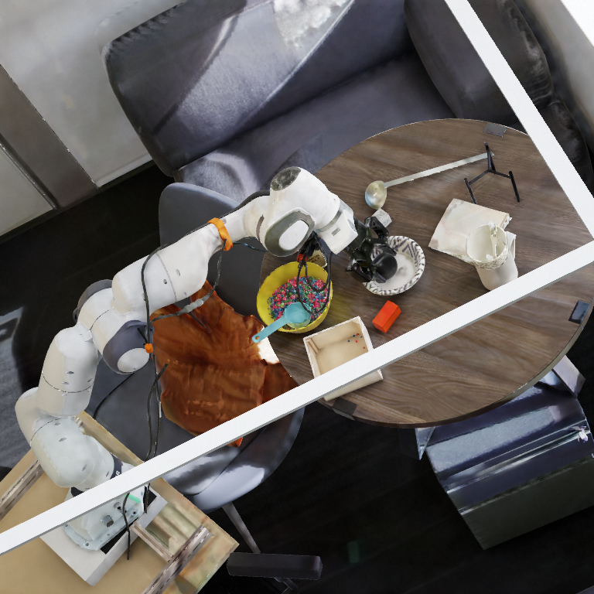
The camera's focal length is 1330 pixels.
Operator: How far does the teal spoon @ [298, 316] lie from the point of view of this shot, in m? No need to be exact.
Robot: 2.9 metres
Operator: How far does the red block @ [382, 321] lie from the point of view of this shot, in m? No need to be exact.
Robot: 2.8 metres
Operator: How far does the yellow bowl @ [293, 270] lie from the point of view of this shot, in m? No need to be exact.
Robot: 3.0 metres
Operator: How far does the spot at [398, 421] lie from the point of view of this shot, in m? No need to be exact.
Robot: 2.7 metres
Operator: How far does the spot at [123, 51] lie from the point of view of this shot, in m? No need to be exact.
Robot: 4.0 metres
